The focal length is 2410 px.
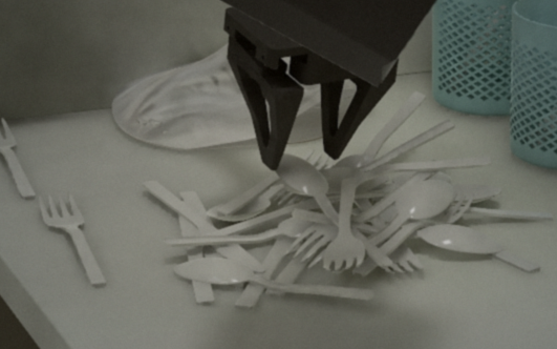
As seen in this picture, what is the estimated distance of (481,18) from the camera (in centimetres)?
176.7

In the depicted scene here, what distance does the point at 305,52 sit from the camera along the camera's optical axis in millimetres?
1489

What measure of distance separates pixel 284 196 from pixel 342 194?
8.0 centimetres

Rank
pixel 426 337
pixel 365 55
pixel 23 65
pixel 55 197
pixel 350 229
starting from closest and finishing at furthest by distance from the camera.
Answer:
pixel 365 55, pixel 426 337, pixel 350 229, pixel 55 197, pixel 23 65

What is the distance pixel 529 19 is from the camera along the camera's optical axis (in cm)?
172.6

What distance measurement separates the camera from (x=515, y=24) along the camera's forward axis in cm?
168.3

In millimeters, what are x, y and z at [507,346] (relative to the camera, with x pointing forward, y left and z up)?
(1418, -134, -101)

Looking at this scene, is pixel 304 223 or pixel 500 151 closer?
pixel 304 223

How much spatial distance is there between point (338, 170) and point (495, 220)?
110 millimetres

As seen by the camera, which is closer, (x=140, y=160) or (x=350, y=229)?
(x=350, y=229)

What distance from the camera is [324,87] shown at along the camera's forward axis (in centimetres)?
157.6

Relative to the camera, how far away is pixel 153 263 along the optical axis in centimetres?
152.4

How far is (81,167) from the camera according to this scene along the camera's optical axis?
1.682 m

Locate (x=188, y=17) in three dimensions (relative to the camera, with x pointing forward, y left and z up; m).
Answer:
(1.798, 0.067, 0.117)

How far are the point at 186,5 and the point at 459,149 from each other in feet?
0.771

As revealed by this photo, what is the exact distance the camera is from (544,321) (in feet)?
4.766

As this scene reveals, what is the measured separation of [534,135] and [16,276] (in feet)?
1.318
